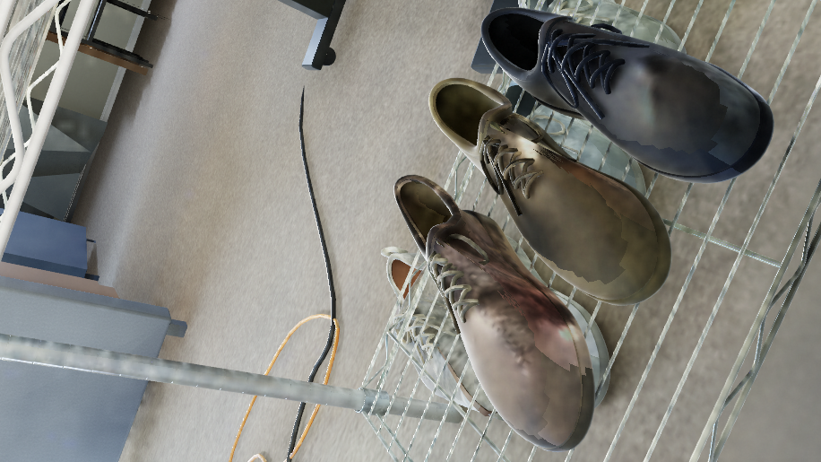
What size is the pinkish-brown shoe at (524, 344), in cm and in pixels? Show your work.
Actual size ≈ 22.5 cm
Edges: (462, 210), (573, 448)
Apparent size = √((573 - 462)² + (448 - 210)²) = 263 px
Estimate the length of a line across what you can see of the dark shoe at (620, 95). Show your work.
Actual size ≈ 7.6 cm
Edges: (605, 136), (642, 39)
Apparent size = √((642 - 605)² + (136 - 39)²) = 104 px
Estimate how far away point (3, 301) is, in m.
1.71
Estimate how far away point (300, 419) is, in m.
1.19
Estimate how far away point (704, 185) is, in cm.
63.9
